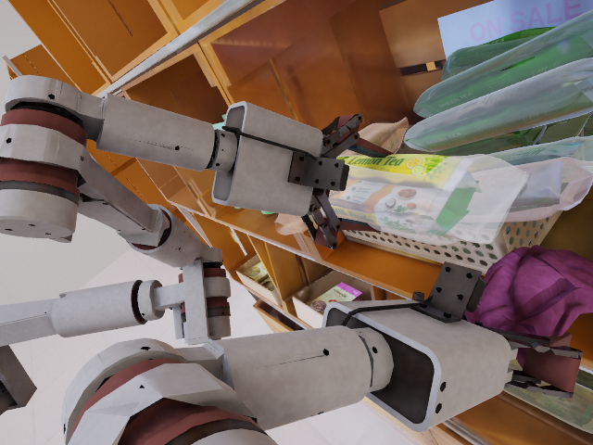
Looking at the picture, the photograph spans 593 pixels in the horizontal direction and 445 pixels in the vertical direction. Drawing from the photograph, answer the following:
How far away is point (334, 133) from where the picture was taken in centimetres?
35.5

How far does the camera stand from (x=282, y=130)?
0.316 metres

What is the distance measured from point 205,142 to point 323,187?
106 mm

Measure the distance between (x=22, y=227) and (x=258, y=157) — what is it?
6.61 inches

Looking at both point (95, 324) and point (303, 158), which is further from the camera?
point (95, 324)

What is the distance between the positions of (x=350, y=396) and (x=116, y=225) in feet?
0.836

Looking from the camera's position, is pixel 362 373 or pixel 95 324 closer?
pixel 362 373

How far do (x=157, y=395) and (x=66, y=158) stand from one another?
18.2 cm

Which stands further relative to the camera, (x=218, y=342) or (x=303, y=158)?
(x=303, y=158)

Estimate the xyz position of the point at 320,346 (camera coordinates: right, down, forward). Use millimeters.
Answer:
(11, 58, 174)

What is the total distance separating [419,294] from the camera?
1.080 ft

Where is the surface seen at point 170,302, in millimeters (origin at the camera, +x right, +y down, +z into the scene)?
(-180, 114, 526)

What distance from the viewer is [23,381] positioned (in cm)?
60.1

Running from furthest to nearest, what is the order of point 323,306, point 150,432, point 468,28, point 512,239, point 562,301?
point 323,306
point 468,28
point 512,239
point 562,301
point 150,432

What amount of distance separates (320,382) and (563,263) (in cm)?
25.7

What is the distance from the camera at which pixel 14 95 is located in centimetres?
22.1

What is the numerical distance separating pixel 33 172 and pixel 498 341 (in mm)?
290

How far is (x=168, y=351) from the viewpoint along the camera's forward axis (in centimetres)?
13.5

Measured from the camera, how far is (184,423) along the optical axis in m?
0.088

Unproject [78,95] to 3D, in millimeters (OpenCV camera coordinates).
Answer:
(-140, -81, 237)

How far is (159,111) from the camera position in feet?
0.882

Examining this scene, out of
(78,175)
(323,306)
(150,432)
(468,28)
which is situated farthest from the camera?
(323,306)

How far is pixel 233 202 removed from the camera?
304 millimetres
